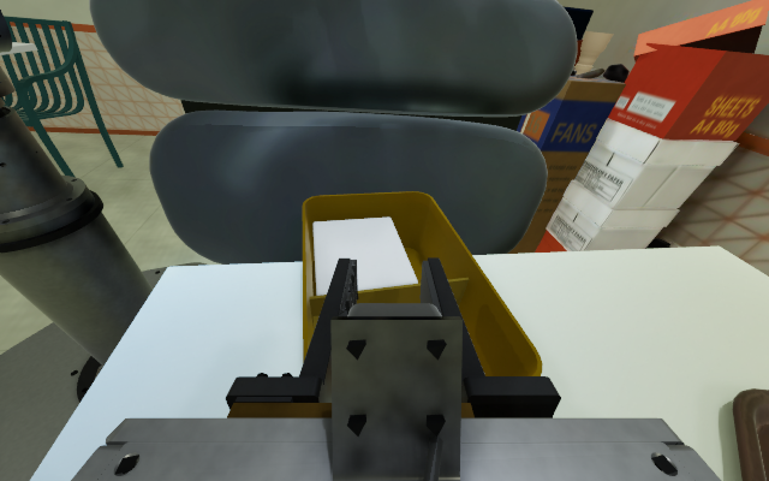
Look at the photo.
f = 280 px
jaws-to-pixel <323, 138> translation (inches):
4 to the left; 1 up; 16 forward
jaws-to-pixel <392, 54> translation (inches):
0 to the right; 6 up; 16 forward
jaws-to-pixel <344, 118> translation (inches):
3 to the left; 2 up; 17 forward
